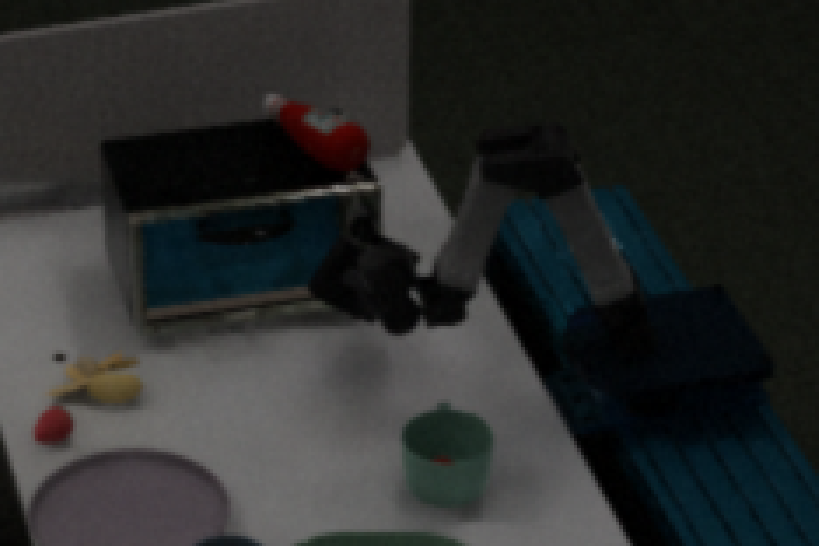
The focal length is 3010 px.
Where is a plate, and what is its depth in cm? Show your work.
Location: (145, 498)
Edges: (28, 514), (230, 514)
Span in pixels = 230 - 28 = 202 px
True span ≈ 27.2 cm
Depth = focal length × true span / span in pixels = 3010 × 27.2 / 202 = 405.3 cm
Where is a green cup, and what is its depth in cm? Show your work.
Location: (456, 442)
Edges: (403, 455), (493, 455)
Span in pixels = 493 - 403 = 90 px
True span ≈ 12.0 cm
Depth = focal length × true span / span in pixels = 3010 × 12.0 / 90 = 401.3 cm
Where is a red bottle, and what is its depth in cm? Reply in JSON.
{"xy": [316, 141], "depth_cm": 432.0}
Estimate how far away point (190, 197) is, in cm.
430.6
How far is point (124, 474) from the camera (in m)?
4.115
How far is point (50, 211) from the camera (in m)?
4.661
